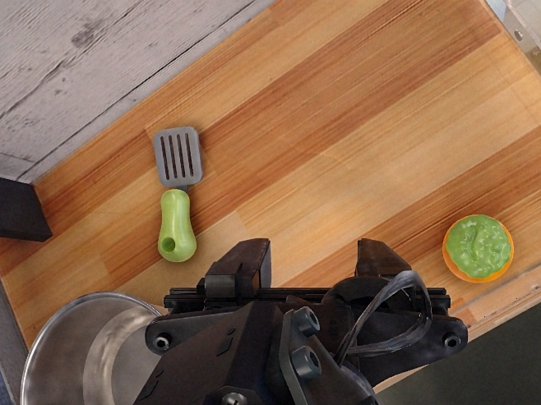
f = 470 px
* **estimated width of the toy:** 3.7 centimetres
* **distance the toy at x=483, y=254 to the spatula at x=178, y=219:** 18.9 centimetres
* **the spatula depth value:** 30.7 centimetres
